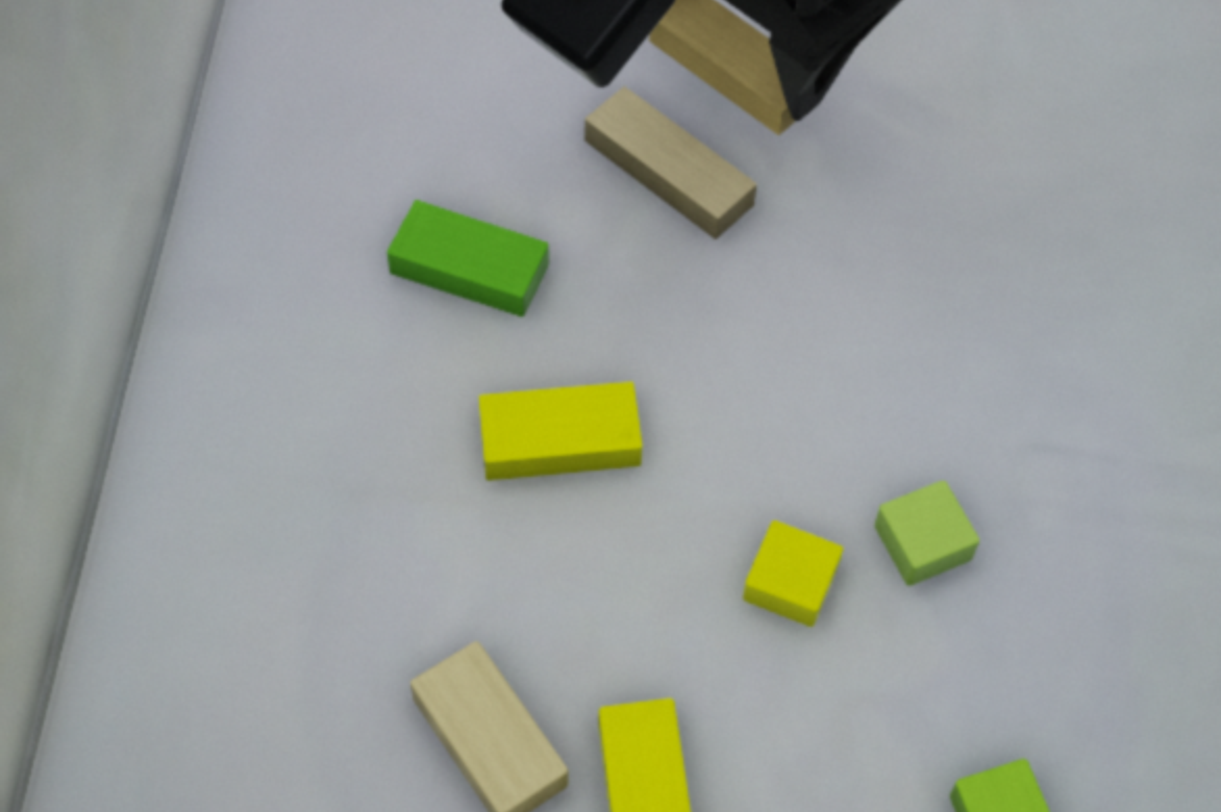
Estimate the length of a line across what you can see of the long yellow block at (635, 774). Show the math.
Physical size ≈ 2.7 cm
Opposite edges: (604, 779), (685, 768)
Size in the image = √((685 − 604)² + (779 − 768)²) = 82 px
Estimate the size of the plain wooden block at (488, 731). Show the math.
Physical size ≈ 5.9 cm
Opposite edges: (441, 662), (538, 805)
Size in the image = √((538 − 441)² + (805 − 662)²) = 173 px
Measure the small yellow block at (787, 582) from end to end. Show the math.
Physical size ≈ 3.1 cm
Opposite edges: (775, 614), (808, 533)
Size in the image = √((808 − 775)² + (614 − 533)²) = 87 px
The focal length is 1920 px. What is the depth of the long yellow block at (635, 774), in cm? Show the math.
Distance from the camera = focal length × physical size ÷ size in the image = 1920 × 2.7 ÷ 82 = 63.2 cm
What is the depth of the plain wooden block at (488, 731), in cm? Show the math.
Distance from the camera = focal length × physical size ÷ size in the image = 1920 × 5.9 ÷ 173 = 65.5 cm
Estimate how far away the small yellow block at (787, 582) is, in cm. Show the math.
Distance from the camera = focal length × physical size ÷ size in the image = 1920 × 3.1 ÷ 87 = 68.4 cm
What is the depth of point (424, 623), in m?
0.68
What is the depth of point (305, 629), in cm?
67.0
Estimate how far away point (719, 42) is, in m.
0.76
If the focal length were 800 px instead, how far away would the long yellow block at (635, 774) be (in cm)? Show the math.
Distance from the camera = focal length × physical size ÷ size in the image = 800 × 2.7 ÷ 82 = 26.3 cm
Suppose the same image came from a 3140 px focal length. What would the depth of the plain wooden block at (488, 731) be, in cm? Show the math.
Distance from the camera = focal length × physical size ÷ size in the image = 3140 × 5.9 ÷ 173 = 107.1 cm
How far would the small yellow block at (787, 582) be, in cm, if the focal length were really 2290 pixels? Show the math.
Distance from the camera = focal length × physical size ÷ size in the image = 2290 × 3.1 ÷ 87 = 81.6 cm
